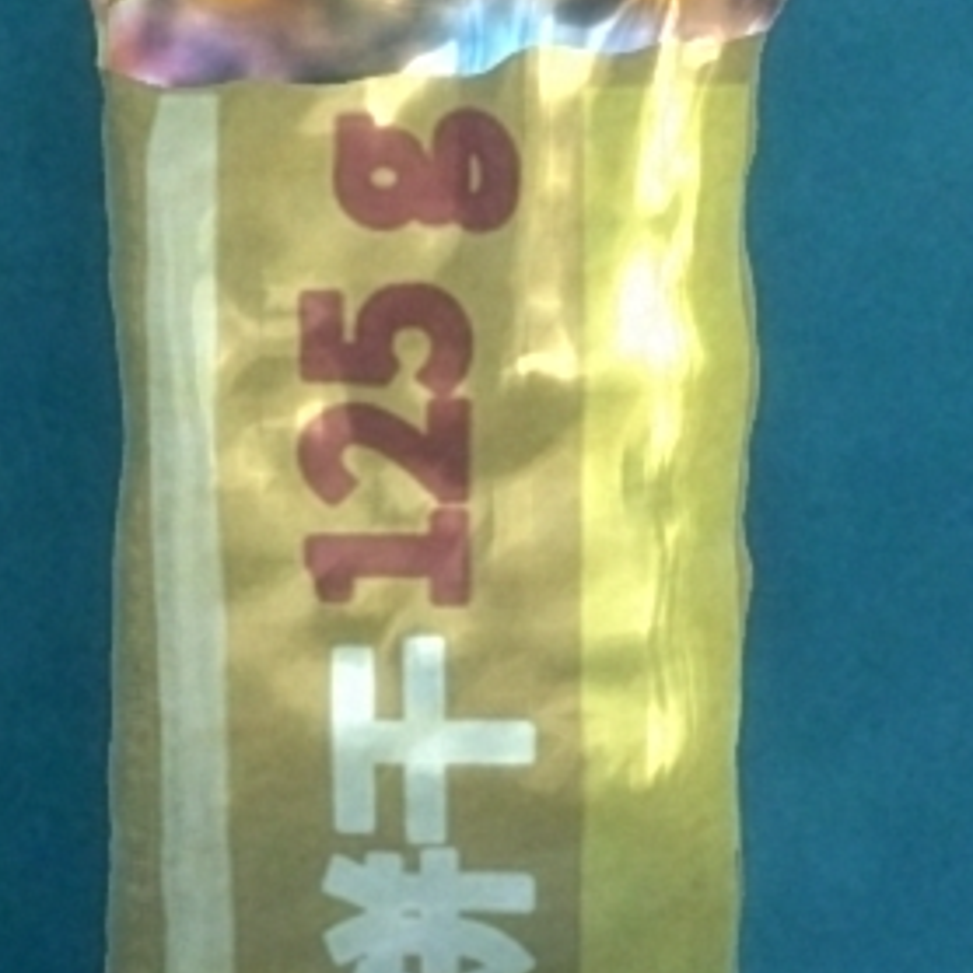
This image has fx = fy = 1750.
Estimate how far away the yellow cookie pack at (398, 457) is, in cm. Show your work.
Actual span ~ 4.3 cm
Edge pixels: (122, 451), (748, 466)
Span in the image = sqrt((748 - 122)**2 + (466 - 451)**2) = 626 px
Distance from the camera = focal length * actual span / span in the image = 1750 * 4.3 / 626 = 12.0 cm
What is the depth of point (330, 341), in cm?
11.7
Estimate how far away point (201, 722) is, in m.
0.122
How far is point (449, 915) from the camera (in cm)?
12.3
